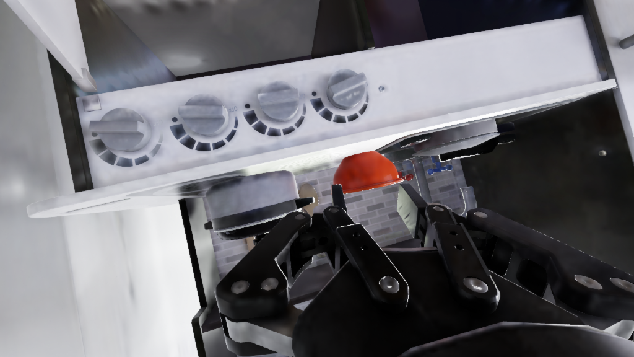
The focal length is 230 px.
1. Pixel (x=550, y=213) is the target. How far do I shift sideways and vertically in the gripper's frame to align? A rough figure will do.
35 centimetres right / 12 centimetres down
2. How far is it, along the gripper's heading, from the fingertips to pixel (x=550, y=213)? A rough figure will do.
20 centimetres
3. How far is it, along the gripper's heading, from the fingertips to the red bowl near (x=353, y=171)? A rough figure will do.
15 centimetres
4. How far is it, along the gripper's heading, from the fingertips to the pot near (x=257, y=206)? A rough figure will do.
9 centimetres
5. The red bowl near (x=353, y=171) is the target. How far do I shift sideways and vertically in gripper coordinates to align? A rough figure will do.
1 centimetre right; 3 centimetres down
